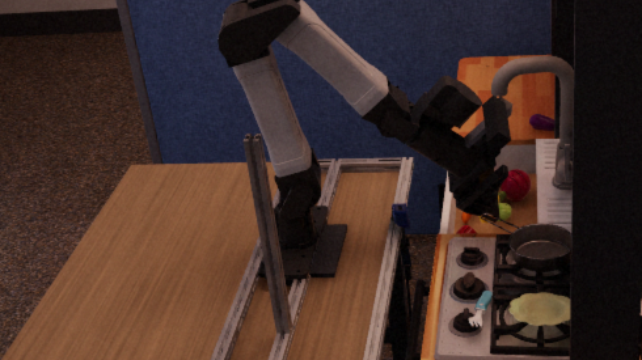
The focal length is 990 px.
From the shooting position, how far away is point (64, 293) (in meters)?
1.589

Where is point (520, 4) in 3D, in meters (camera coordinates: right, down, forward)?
(0.439, -0.386, 2.161)

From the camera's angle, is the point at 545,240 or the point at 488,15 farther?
the point at 488,15

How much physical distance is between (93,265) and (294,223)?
1.182 ft

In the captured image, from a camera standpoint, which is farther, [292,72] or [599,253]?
[292,72]

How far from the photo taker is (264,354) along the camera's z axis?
140.0 centimetres

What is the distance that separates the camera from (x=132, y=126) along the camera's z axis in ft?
10.959

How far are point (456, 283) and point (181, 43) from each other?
1151mm

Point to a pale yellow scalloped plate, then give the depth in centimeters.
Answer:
(537, 304), 137.3 centimeters

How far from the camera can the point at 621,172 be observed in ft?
3.673

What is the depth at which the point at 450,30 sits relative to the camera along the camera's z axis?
222.0 cm

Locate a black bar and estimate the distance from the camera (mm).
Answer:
(413, 335), 1455 mm

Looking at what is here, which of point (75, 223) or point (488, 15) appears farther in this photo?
point (75, 223)

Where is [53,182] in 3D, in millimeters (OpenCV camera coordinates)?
(-825, 8, 3055)

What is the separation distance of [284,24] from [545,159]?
640 millimetres

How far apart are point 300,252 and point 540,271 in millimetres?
375

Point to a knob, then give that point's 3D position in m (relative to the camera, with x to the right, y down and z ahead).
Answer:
(468,287), at (0.212, 0.155, 1.422)

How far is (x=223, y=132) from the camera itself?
2.460m

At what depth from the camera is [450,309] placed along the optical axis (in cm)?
141.7

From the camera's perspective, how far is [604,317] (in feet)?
4.022
